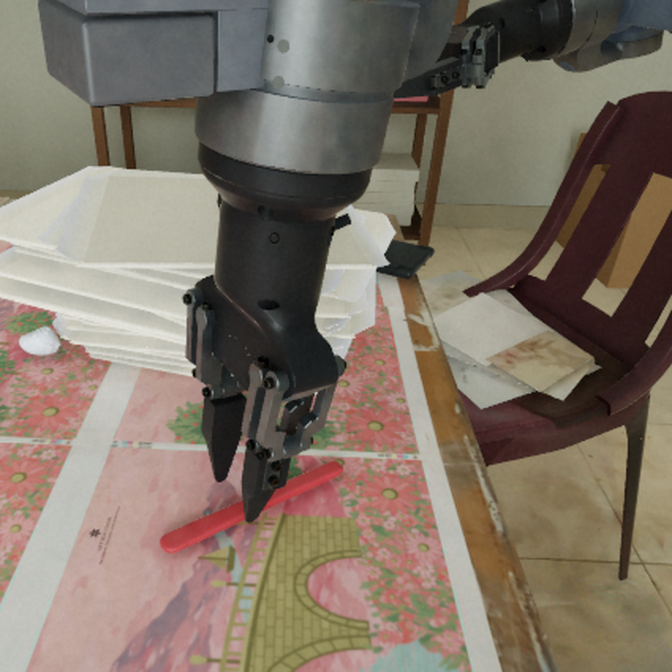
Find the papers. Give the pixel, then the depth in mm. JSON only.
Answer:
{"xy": [494, 353], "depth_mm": 1056}

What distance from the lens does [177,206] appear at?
1.577 feet

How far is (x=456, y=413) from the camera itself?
48.0 centimetres

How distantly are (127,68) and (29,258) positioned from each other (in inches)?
11.66

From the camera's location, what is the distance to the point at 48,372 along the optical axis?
1.593 ft

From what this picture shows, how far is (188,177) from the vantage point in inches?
21.43

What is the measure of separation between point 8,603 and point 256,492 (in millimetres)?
139

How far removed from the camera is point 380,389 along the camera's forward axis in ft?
1.640

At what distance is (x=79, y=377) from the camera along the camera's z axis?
483 mm

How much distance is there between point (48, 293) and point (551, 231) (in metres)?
0.984

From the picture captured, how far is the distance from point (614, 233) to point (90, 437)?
0.975m

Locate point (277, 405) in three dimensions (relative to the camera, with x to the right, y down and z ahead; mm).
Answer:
(-26, 31, 276)

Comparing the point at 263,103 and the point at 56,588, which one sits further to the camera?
the point at 56,588

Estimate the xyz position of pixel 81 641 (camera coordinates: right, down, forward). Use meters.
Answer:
(-0.123, 0.148, 0.288)

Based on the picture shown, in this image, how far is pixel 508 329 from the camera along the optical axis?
1.133 metres

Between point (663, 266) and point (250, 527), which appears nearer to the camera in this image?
point (250, 527)

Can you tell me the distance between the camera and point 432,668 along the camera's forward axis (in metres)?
0.296

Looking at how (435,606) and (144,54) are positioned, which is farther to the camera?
(435,606)
